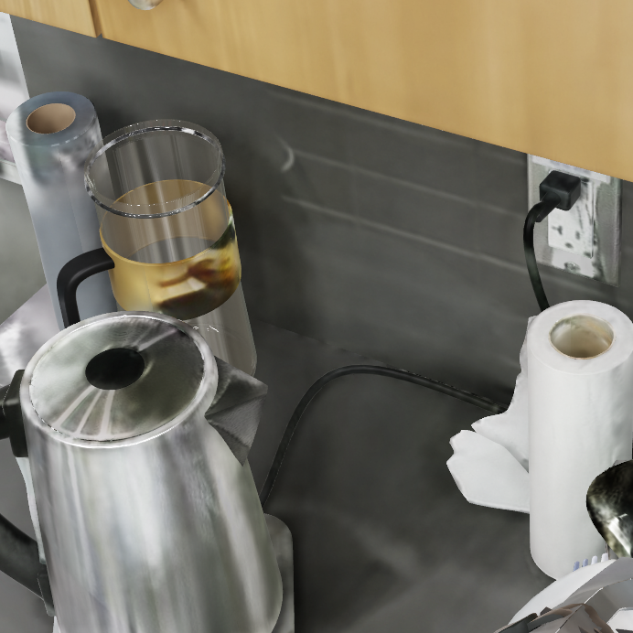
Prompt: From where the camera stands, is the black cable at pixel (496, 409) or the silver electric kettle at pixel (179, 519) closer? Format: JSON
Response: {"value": "silver electric kettle"}

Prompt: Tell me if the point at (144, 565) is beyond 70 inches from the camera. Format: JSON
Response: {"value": false}

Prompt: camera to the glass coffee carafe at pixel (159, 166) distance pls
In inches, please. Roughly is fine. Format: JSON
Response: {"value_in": 53}

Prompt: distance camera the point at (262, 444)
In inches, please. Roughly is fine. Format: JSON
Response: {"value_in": 54}

